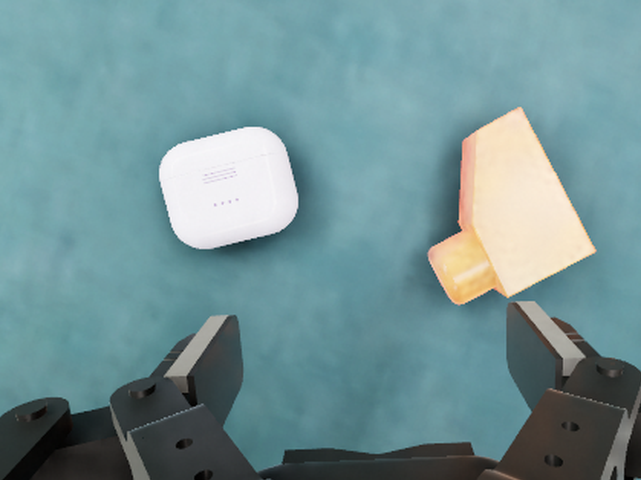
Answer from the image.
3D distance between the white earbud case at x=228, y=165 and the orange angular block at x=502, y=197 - 10.8cm.
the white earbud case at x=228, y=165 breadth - 5.2cm.
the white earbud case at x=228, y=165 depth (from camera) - 20.1cm.
